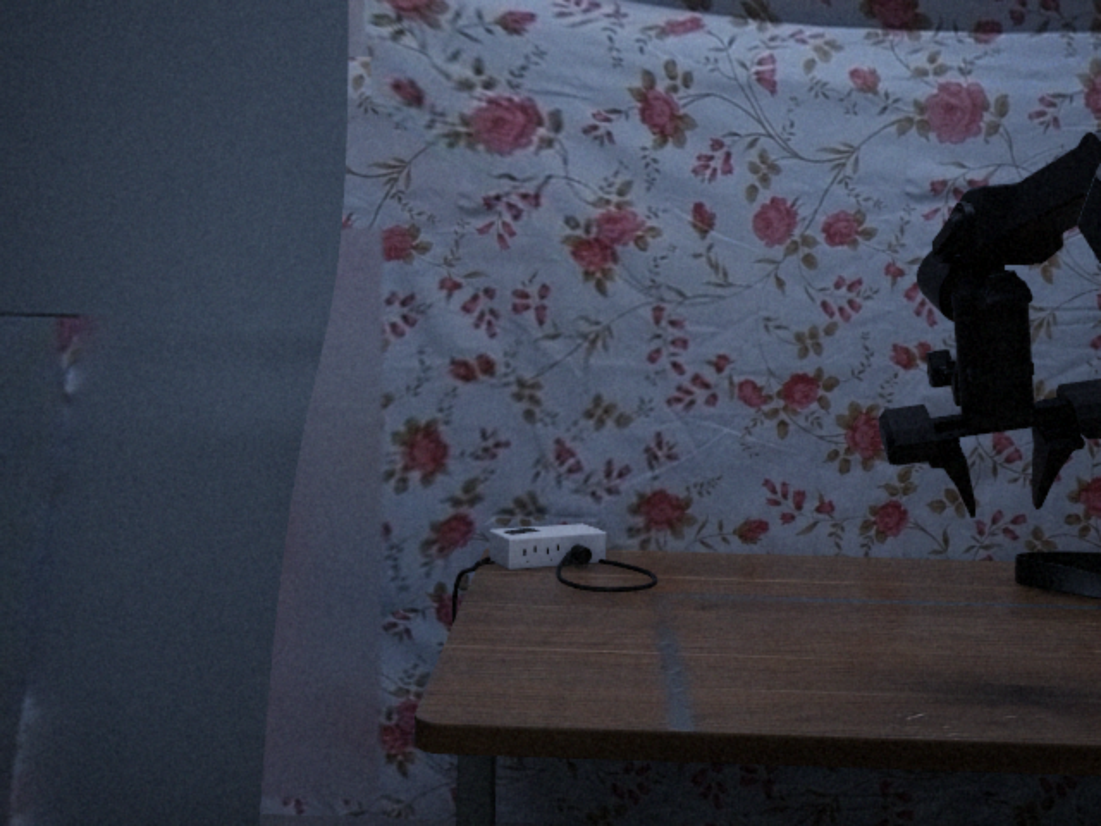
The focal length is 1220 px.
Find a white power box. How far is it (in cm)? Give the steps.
Position in the image: (565, 537)
Endpoints: (488, 550), (605, 543)
Apparent size = sqrt((605 - 488)^2 + (550 - 543)^2) = 117 px
True size: about 15.1 cm
Distance = focal length * true size / apparent size = 1220 * 15.1 / 117 = 157.5 cm
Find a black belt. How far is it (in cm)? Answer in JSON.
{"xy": [1084, 582], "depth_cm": 144.8}
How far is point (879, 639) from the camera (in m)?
1.238
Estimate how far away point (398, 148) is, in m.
1.623
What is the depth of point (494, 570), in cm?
152.3
